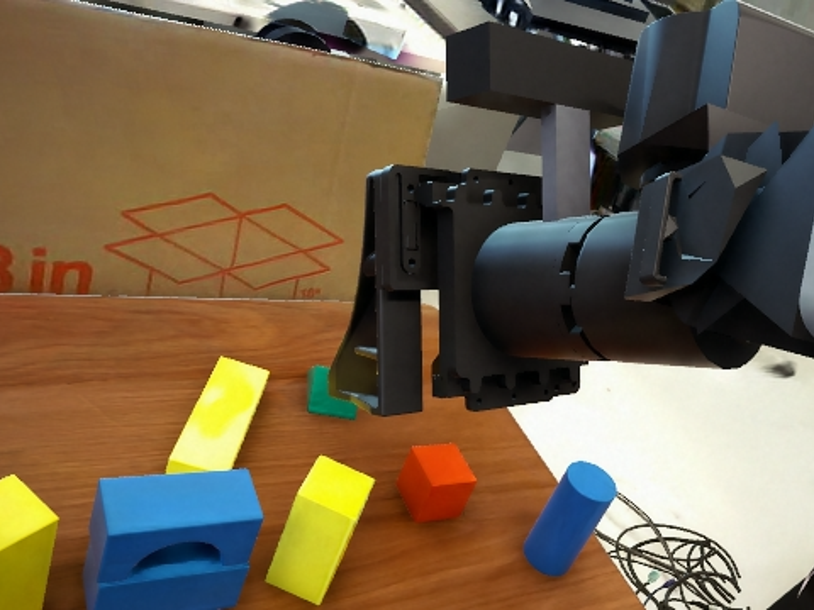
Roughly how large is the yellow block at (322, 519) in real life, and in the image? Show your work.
Real span ≈ 6.6 cm
Edges: (291, 592), (345, 466)
Apparent span = √((345 − 291)² + (592 − 466)²) = 137 px
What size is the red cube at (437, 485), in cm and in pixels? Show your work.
Real span ≈ 4.7 cm
Edges: (418, 445), (454, 518)
Apparent span = √((454 − 418)² + (518 − 445)²) = 81 px
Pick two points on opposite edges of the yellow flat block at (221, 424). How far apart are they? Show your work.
Real span ≈ 3.0 cm
Edges: (191, 412), (245, 434)
Apparent span = √((245 − 191)² + (434 − 412)²) = 58 px
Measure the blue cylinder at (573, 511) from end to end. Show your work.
Real span ≈ 6.7 cm
Edges: (538, 570), (600, 467)
Apparent span = √((600 − 538)² + (570 − 467)²) = 120 px
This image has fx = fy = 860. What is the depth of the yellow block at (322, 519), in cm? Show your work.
Distance from the camera = focal length × real span ÷ apparent span = 860 × 6.6 ÷ 137 = 41.4 cm
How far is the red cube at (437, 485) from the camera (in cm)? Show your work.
Distance from the camera = focal length × real span ÷ apparent span = 860 × 4.7 ÷ 81 = 49.9 cm
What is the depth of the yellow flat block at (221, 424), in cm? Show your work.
Distance from the camera = focal length × real span ÷ apparent span = 860 × 3.0 ÷ 58 = 44.5 cm
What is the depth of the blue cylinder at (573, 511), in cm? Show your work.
Distance from the camera = focal length × real span ÷ apparent span = 860 × 6.7 ÷ 120 = 48.0 cm
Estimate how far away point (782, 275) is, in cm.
20.1
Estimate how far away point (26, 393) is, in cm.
43.8
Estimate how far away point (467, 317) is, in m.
0.345
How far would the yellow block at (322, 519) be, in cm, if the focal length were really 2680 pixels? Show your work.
Distance from the camera = focal length × real span ÷ apparent span = 2680 × 6.6 ÷ 137 = 129.1 cm
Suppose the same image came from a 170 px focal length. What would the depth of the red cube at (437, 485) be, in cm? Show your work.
Distance from the camera = focal length × real span ÷ apparent span = 170 × 4.7 ÷ 81 = 9.9 cm
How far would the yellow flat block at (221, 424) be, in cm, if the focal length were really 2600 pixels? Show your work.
Distance from the camera = focal length × real span ÷ apparent span = 2600 × 3.0 ÷ 58 = 134.5 cm
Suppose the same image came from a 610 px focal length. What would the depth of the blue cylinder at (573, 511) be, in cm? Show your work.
Distance from the camera = focal length × real span ÷ apparent span = 610 × 6.7 ÷ 120 = 34.1 cm
